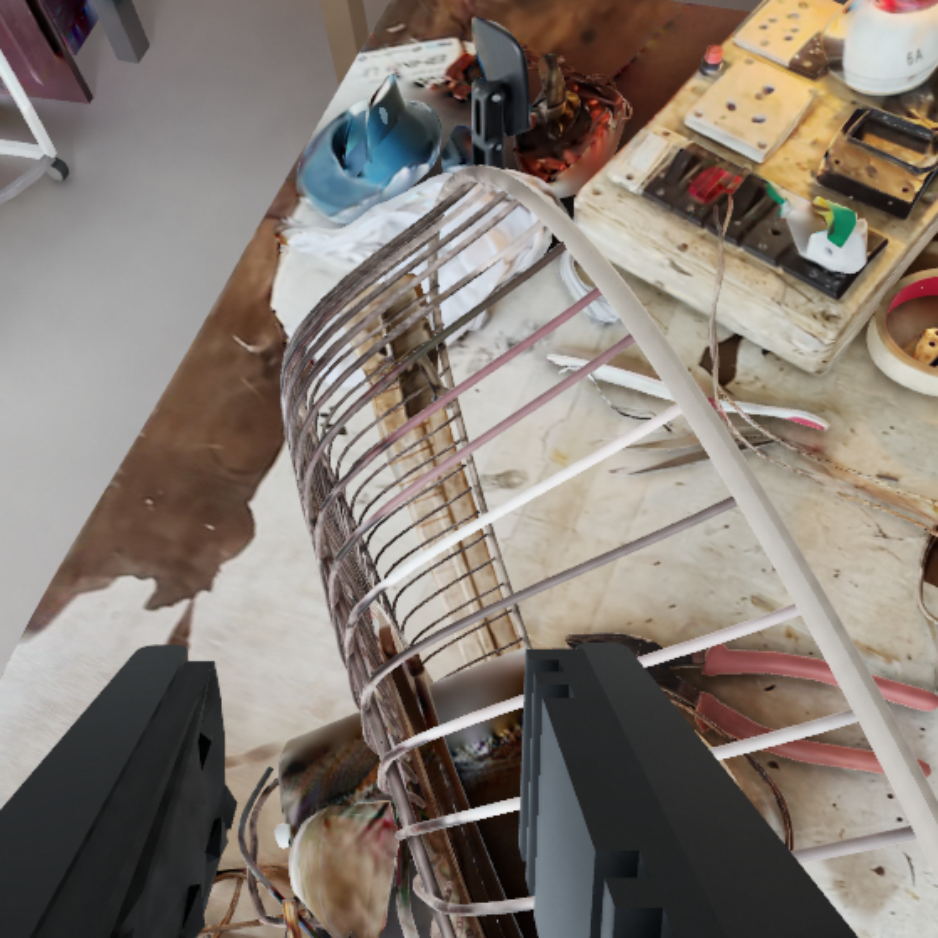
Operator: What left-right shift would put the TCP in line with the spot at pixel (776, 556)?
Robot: right: 4.6 cm
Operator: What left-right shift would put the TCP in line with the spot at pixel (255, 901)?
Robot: left: 3.7 cm
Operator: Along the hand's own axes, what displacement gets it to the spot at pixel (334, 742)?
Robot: left: 1.5 cm; down: 9.3 cm; forward: 17.3 cm
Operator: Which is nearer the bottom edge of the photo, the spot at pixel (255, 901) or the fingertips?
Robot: the spot at pixel (255, 901)
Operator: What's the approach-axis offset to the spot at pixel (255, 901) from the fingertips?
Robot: about 15.9 cm
